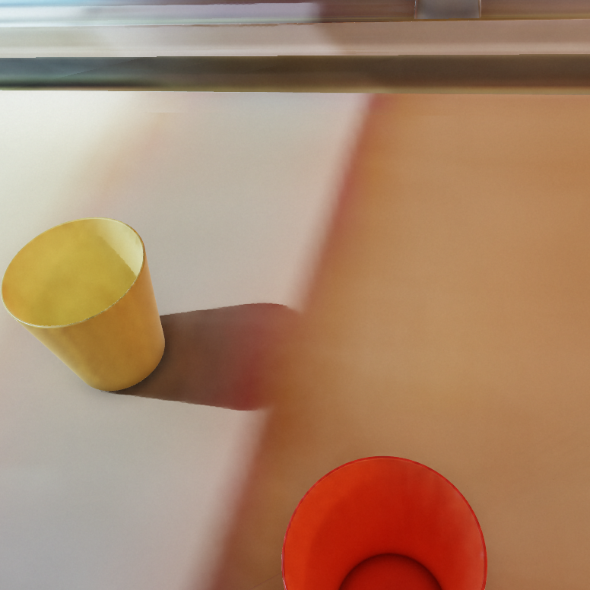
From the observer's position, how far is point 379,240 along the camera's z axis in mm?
468

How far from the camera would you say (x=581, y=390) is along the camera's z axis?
38.1cm

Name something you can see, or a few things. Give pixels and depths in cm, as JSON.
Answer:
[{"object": "yellow plastic cup", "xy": [99, 268], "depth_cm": 42.4}]

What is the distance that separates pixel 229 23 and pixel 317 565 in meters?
0.437

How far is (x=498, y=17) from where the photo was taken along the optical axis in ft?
1.734

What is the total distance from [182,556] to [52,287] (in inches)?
6.53

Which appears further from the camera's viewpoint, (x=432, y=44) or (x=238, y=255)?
(x=432, y=44)

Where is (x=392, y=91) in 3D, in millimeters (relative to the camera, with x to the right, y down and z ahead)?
(84, -176, 589)

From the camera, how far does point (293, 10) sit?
57.2 centimetres

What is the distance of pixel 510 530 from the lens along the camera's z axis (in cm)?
34.3

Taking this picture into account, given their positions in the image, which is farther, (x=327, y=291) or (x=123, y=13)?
(x=123, y=13)

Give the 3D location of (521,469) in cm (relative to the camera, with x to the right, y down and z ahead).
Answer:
(11.6, 8.8, 36.0)

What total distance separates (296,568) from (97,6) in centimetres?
52.2

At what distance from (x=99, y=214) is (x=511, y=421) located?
0.321 meters

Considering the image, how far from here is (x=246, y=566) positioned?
35.2 centimetres

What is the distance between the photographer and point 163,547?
14.33 inches

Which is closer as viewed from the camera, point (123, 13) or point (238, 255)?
point (238, 255)

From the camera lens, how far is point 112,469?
1.292 feet
